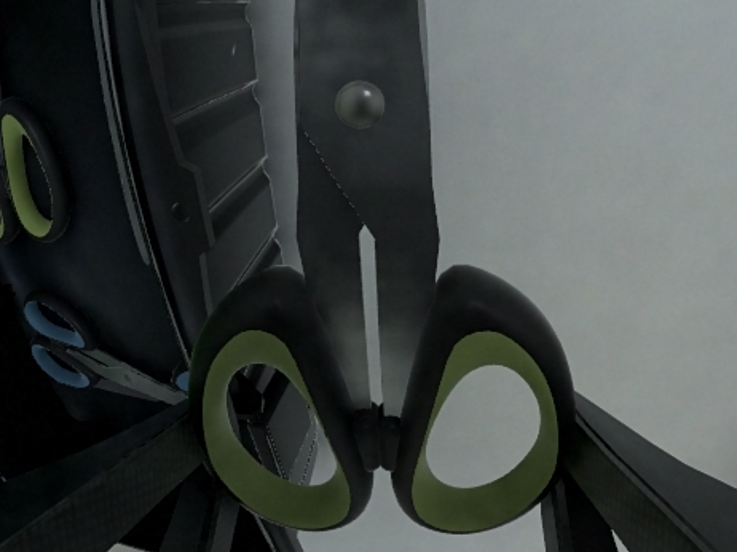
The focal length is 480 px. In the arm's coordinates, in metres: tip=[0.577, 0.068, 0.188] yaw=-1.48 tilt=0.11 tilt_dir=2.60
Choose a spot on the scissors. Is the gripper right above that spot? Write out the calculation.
Scissors: pixel (64, 337)
Spot straight below the gripper: (418, 203)
Offset right in the image ≈ -0.193 m
Offset up in the image ≈ -0.068 m
Image right, in the arm's axes = (cos(yaw), sin(yaw)) = (cos(-1.48), sin(-1.48)) = (0.091, -0.996)
Image up, in the arm's axes = (-sin(yaw), cos(yaw)) = (0.996, 0.091)
Move = offset right · image right + offset up · image up = -0.193 · (0.091, -0.996) + (-0.068) · (0.996, 0.091) = (-0.085, 0.186) m
Target = tip + move = (0.577, 0.068) + (-0.085, 0.186) = (0.492, 0.254) m
Distance to move = √((-0.085)² + 0.186²) = 0.205 m
Lined up (within 0.02 m)? 0.205 ≥ 0.02, so no
